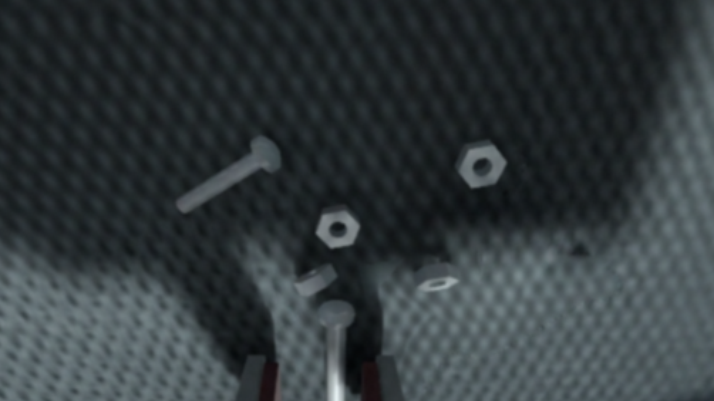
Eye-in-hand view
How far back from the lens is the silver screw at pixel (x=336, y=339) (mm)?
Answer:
104
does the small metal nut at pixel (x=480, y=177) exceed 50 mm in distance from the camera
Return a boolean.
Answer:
True
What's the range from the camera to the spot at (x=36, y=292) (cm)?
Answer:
10.0
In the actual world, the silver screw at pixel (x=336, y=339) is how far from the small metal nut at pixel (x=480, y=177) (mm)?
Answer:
43
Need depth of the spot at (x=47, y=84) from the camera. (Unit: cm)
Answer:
8.4
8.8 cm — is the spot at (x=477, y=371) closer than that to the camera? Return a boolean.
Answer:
False
